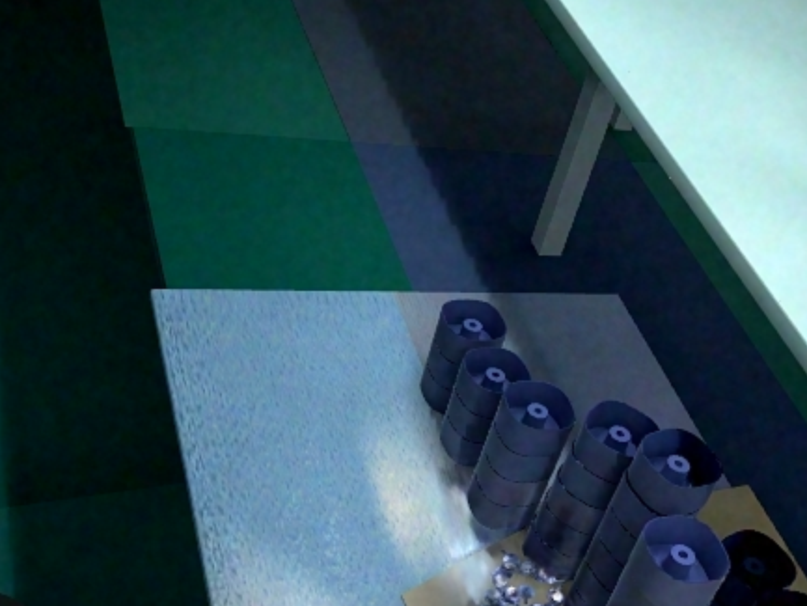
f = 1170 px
Confirm or deny: the dark round container @ <681, 465> is wider than 170 millimeters. nope
depth of the dark round container @ <681, 465>
Answer in mm. roughly 1194 millimeters
